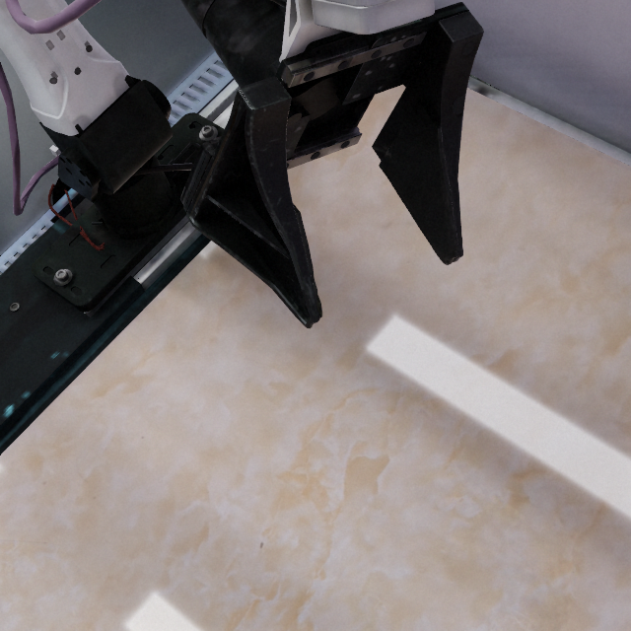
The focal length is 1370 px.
When you look at this photo, can you tell me which of the two, the spot at <401, 251> or the spot at <260, 99>, is positioned farther away from the camera that took it?
A: the spot at <401, 251>
B: the spot at <260, 99>
Answer:
A
Looking at this photo, what's the depth of the spot at <129, 391>?
A: 51.4 cm
B: 106.0 cm
C: 25.0 cm
Answer:
B
What's the depth to the spot at <24, 105>?
A: 126.1 cm
B: 452.5 cm
C: 238.9 cm
Answer:
A
